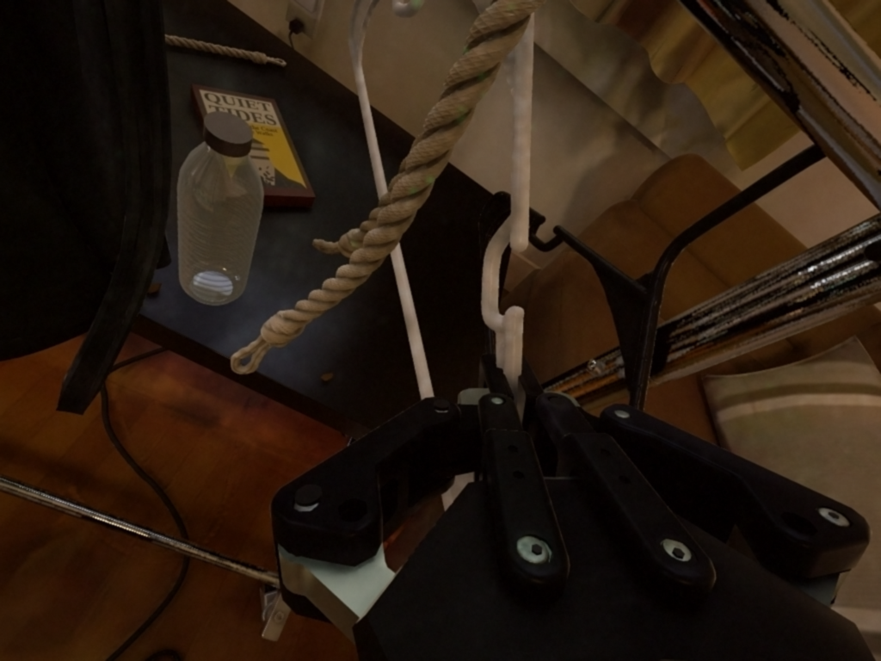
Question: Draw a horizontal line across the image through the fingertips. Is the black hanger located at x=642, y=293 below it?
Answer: no

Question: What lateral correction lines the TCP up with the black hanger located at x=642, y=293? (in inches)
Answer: 3.0 to the right

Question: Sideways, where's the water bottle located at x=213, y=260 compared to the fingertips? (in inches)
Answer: 8.6 to the left

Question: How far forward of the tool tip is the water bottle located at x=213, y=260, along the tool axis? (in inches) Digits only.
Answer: 7.3

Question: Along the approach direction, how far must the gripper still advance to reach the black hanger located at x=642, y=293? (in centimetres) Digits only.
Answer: 3.6

